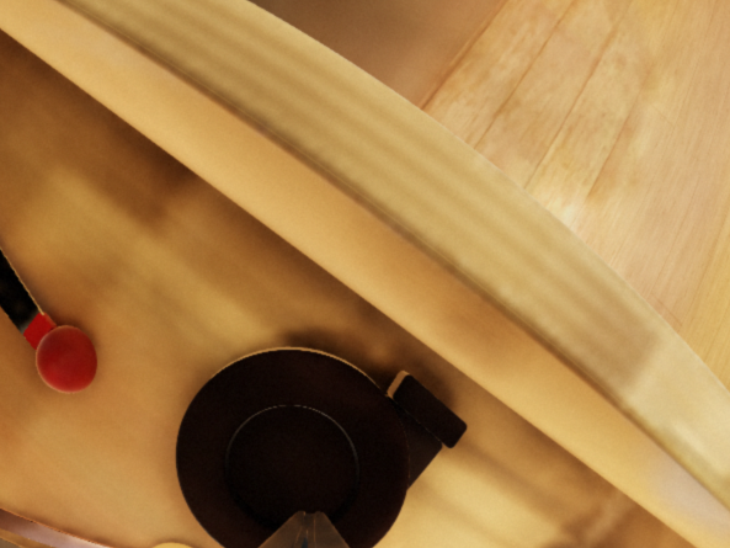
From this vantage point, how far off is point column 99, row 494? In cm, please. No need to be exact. 12 cm
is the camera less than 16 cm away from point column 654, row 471 yes
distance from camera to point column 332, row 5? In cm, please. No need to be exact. 17 cm
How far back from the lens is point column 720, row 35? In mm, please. 1090 mm
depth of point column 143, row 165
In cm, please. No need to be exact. 13 cm
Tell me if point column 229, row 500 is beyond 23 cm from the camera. no
